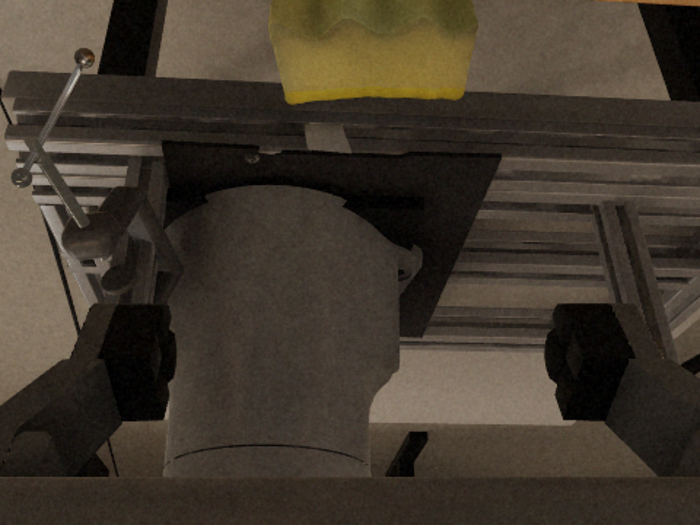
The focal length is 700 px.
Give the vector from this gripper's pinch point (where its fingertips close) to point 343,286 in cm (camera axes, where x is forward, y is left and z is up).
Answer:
(23.7, 0.6, -0.1)

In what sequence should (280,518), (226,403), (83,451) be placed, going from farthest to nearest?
1. (226,403)
2. (83,451)
3. (280,518)

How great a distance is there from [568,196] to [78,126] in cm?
28.2

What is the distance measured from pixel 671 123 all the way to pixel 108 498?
0.40 meters

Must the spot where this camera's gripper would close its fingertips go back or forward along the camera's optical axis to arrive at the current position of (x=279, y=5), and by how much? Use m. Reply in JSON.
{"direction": "forward", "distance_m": 0.046}

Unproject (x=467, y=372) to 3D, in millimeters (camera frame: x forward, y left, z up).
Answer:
(736, -123, -115)

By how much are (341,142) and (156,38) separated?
0.894 feet

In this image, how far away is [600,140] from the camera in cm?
40.6

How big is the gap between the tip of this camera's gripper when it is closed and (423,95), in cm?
9.9

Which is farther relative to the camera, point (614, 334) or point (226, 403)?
point (226, 403)

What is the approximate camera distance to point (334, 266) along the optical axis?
0.38m

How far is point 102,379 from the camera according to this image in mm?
126

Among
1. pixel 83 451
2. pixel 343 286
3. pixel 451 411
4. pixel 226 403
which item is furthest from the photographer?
pixel 451 411

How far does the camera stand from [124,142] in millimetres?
365

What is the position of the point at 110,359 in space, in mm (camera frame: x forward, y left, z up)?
(125, 43, -17)

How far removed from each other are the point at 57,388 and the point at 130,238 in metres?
0.25

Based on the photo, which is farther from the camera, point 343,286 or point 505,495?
point 343,286

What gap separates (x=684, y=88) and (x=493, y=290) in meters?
0.23

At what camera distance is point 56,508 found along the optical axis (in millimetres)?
91

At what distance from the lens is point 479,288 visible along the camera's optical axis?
57.5cm

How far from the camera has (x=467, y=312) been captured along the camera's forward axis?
1.964 feet

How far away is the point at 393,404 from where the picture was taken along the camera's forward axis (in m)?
0.82

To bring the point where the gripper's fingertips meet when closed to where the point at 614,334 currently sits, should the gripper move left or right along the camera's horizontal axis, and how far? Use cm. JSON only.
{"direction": "right", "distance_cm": 4.7}

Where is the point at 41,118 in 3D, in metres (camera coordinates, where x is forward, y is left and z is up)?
(0.377, 0.168, 0.078)

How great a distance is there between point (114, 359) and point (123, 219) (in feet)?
0.69

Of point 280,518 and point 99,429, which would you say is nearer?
point 280,518

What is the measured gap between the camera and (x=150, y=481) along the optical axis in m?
0.10
